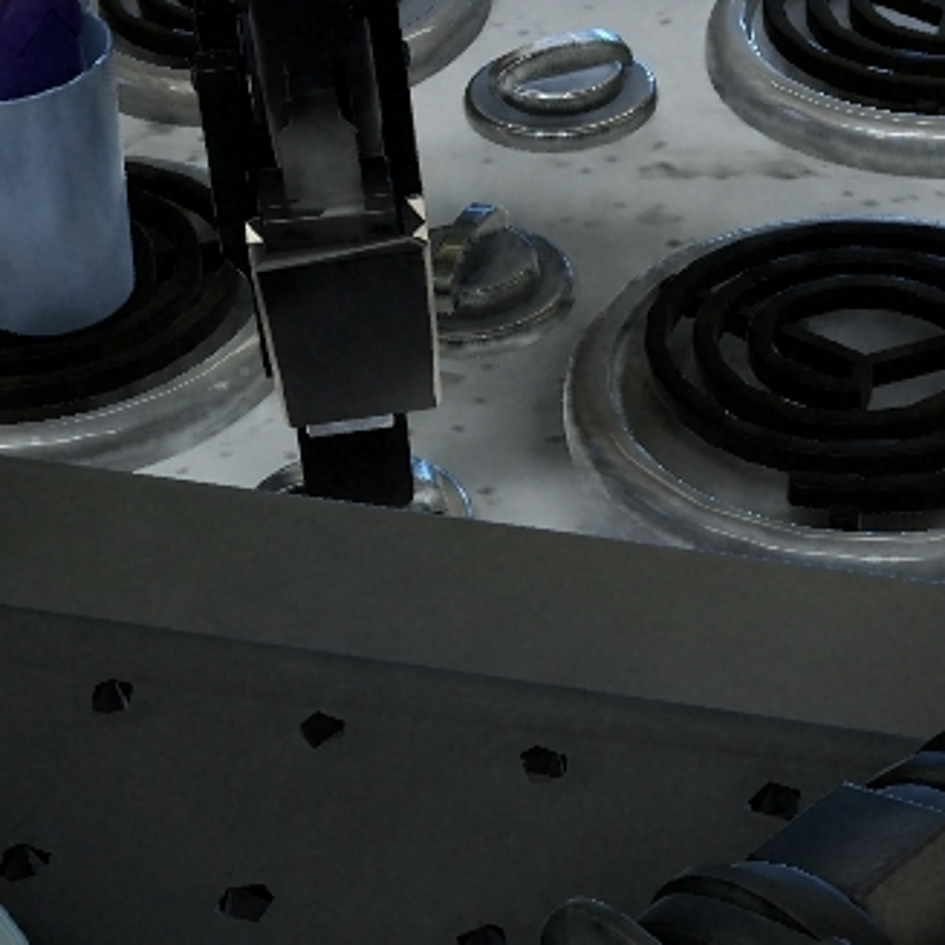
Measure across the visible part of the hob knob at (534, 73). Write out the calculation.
Real span: about 3.6 cm
Endpoints: (488, 73), (620, 73)
Span in the image = 620 - 488 = 132 px
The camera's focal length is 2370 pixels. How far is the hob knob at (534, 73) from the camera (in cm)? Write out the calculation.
Depth = focal length * real span / span in the image = 2370 * 3.6 / 132 = 64.6 cm
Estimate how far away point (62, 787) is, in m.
0.259
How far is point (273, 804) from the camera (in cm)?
25.4
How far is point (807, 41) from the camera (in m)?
0.639
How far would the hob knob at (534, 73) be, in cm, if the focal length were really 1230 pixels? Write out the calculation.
Depth = focal length * real span / span in the image = 1230 * 3.6 / 132 = 33.5 cm
